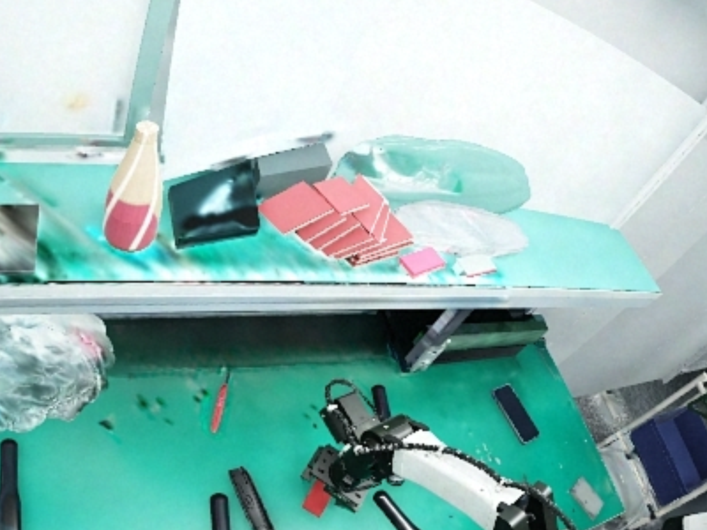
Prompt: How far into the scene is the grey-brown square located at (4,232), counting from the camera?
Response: Roughly 55.1 cm

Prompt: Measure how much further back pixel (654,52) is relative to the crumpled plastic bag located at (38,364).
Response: Roughly 13.2 cm

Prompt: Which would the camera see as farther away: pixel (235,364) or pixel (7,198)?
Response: Pixel (235,364)

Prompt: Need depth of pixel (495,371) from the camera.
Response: Roughly 134.7 cm

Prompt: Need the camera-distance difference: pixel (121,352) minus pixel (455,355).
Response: Roughly -32.3 cm

